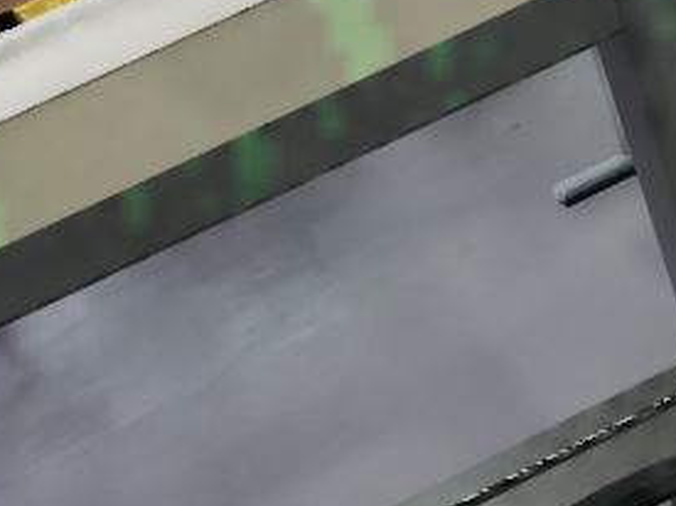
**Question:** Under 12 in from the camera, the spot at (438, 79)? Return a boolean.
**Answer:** false

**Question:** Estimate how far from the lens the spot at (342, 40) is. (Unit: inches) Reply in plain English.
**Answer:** 6.6 in from the camera.

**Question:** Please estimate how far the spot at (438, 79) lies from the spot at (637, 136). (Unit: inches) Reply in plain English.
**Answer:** Looks like 4.5 in.

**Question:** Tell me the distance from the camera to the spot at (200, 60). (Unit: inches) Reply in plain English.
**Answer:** Maybe 6.5 in.

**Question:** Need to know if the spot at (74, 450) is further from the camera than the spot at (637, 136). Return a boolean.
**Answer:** true

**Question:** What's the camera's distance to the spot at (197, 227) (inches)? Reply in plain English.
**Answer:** That's 16.5 in.

